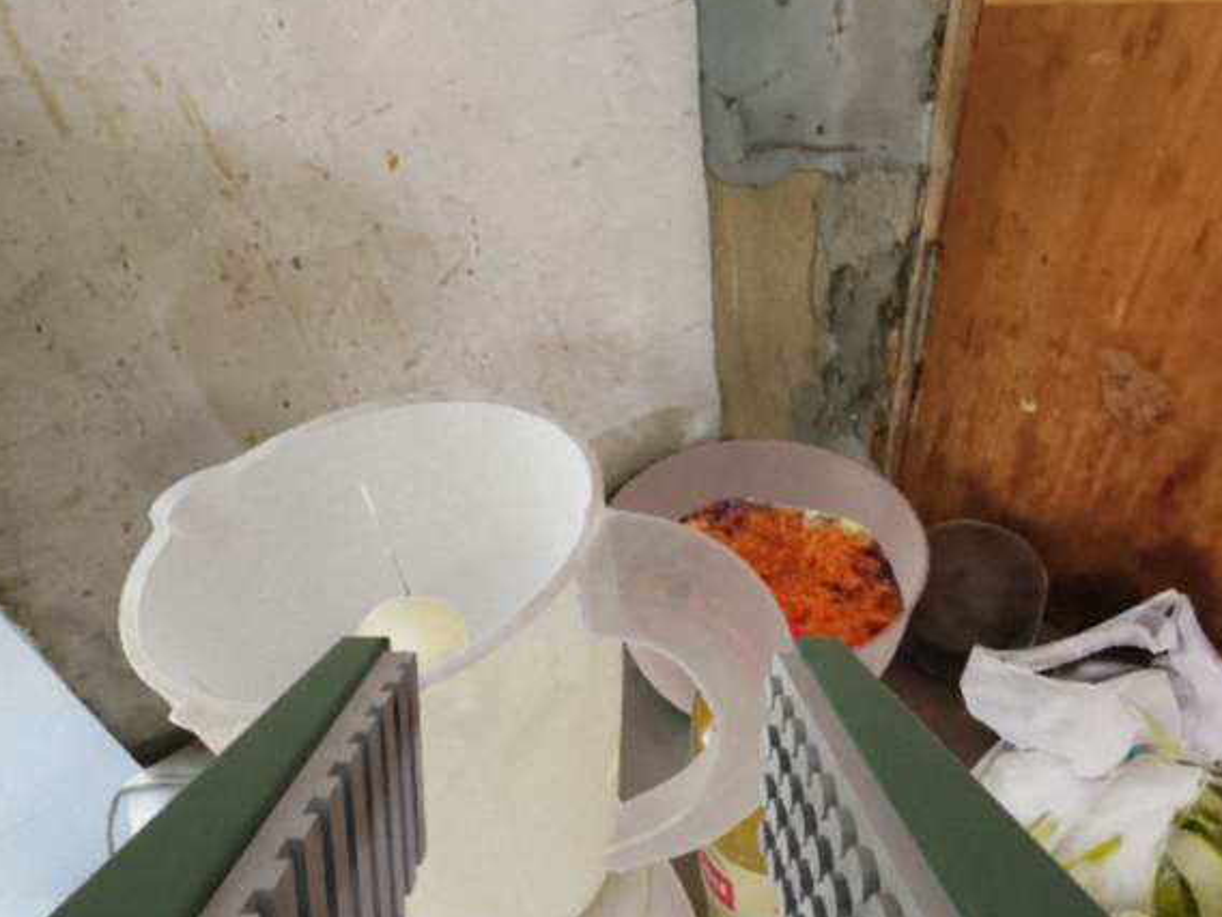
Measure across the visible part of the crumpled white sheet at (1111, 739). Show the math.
Physical size ≈ 15.1 cm
Opposite edges: (1081, 633), (1153, 886)
Size in pixels = √((1153 - 1081)² + (886 - 633)²) = 263 px
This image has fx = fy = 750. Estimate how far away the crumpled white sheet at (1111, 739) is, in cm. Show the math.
Depth = focal length × physical size / size in pixels = 750 × 15.1 / 263 = 43.1 cm
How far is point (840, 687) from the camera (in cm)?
6.2
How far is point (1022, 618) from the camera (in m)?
0.571
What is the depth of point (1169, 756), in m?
0.439
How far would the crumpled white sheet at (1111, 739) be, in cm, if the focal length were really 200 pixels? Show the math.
Depth = focal length × physical size / size in pixels = 200 × 15.1 / 263 = 11.5 cm
